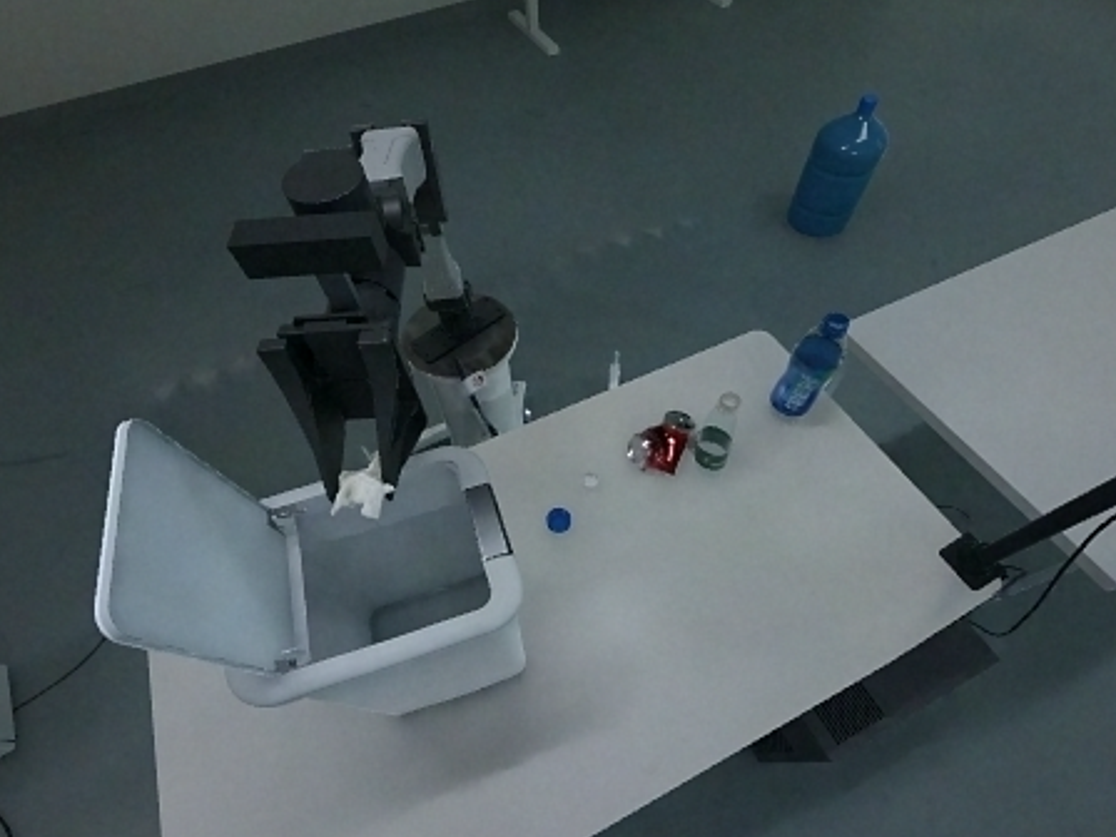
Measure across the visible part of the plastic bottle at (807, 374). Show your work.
Actual span ~ 20.1 cm
Opposite edges: (782, 421), (839, 314)
Span in pixels = sqrt((839 - 782)**2 + (421 - 314)**2) = 121 px
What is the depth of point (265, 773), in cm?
68.2
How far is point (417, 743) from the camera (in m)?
0.69
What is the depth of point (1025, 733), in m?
1.31
